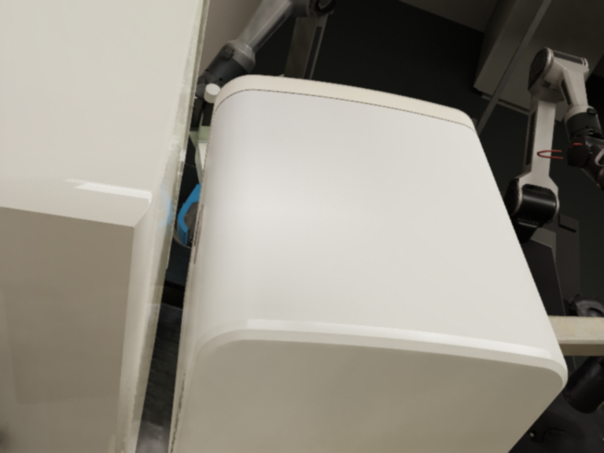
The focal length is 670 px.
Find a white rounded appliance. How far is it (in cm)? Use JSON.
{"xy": [381, 322], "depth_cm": 42.7}
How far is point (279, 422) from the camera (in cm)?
48.0
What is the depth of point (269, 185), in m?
0.505
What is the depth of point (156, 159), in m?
0.343
